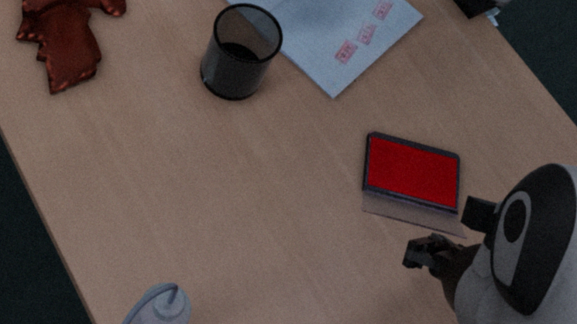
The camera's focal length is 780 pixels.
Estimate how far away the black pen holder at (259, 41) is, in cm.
101.1
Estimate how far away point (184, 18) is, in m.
1.057
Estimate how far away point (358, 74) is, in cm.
105.9
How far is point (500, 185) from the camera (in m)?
1.016
